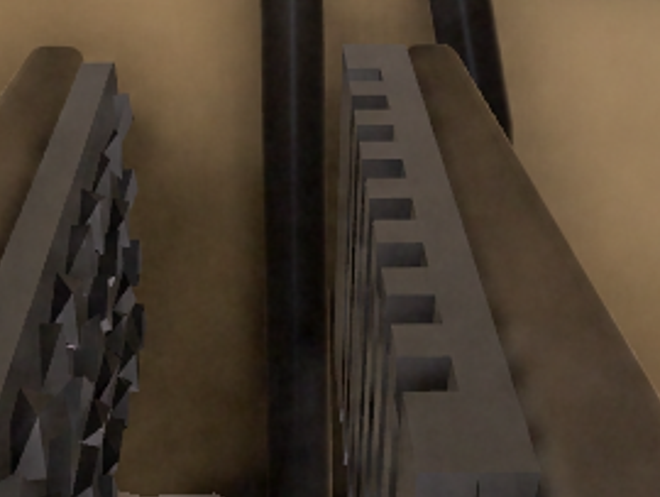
> How far back from the lens is the point at (113, 302)?
A) 3.8 cm
B) 2.2 cm
C) 6.7 cm
C) 6.7 cm
> What's the depth of the point at (629, 89) in this frame?
A) 5.2 cm
B) 3.2 cm
C) 1.9 cm
D) 8.5 cm
D) 8.5 cm
> Let me know whether the point at (108, 86) is farther from the camera than 3 cm.
A) Yes
B) No
A) Yes
